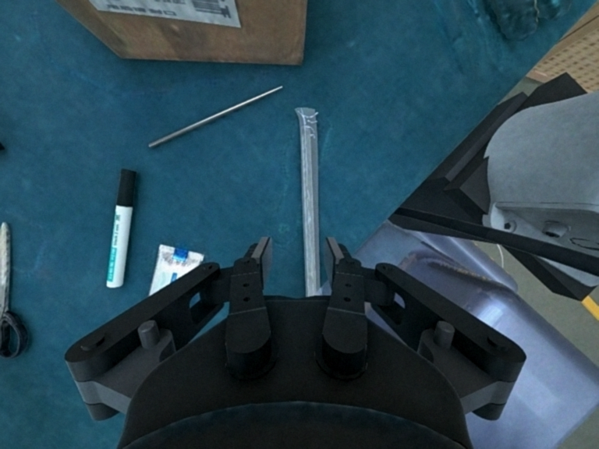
what depth is the white marker at column 117, row 275 at
Use cm. Format: JSON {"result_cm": 24.9}
So how far away from us is pixel column 493, row 51 in this picture in cm? Format: JSON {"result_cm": 24.5}
Give me the range from the camera to the thin metal rod at column 174, row 134. Use cm. Format: JSON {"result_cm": 24.6}
What depth does the camera see the long thin strip at column 311, row 129 at in cm? Format: JSON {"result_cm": 23.8}
Compute the depth of pixel column 227, row 61 in camera coordinates. Use cm. Format: JSON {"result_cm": 24.4}
